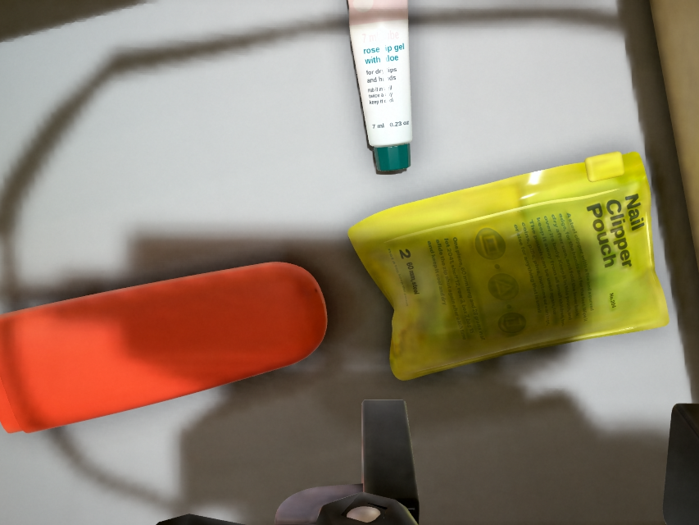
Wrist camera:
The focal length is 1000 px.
Query: Depth estimate for the yellow pouch near column 583, row 225, please. Answer in centimetres. Round it. Answer in a sentence.
Result: I'd estimate 32 cm.
Query: Please give distance of the yellow pouch near column 583, row 225 from the small white tube near column 373, row 29. Answer in centimetres. Round it. Tell me briefly.
Result: Roughly 9 cm.
Query: What depth would a depth sensor at the camera report for the coral-red case near column 48, row 362 in centimetres? Round it. Answer in a sentence.
Result: The coral-red case near column 48, row 362 sits about 34 cm away.
Query: Less than 80 cm from the camera: is that where pixel column 615, row 92 is? (Y/N)
Result: Y
Query: Range to the small white tube near column 373, row 29 in centimetres? Round it. Tell me briefly.
Result: 32 cm, roughly.
Query: is pixel column 305, row 64 closer than 50 cm to the camera
(Y/N)
Result: Y
Query: Measure the straight-line distance from the coral-red case near column 48, row 362 to pixel column 615, row 92. Answer in centimetres. Round it. Tell me briefly.
Result: ~21 cm
